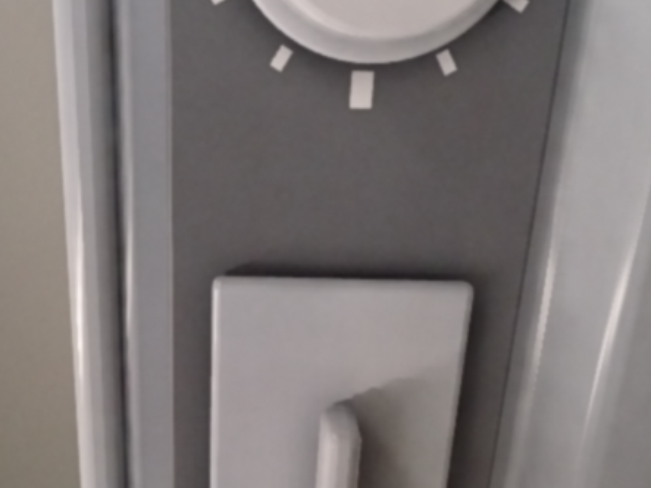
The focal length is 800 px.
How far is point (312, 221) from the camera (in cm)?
14.9
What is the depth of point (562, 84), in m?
0.142
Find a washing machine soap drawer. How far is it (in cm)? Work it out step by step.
Location: (299, 391)
Endpoints: (211, 412), (456, 415)
Size in pixels = sqrt((456 - 211)^2 + (415 - 412)^2) = 245 px
Real size: about 4.9 cm
Distance = focal length * real size / size in pixels = 800 * 4.9 / 245 = 16.0 cm
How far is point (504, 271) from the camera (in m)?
0.152
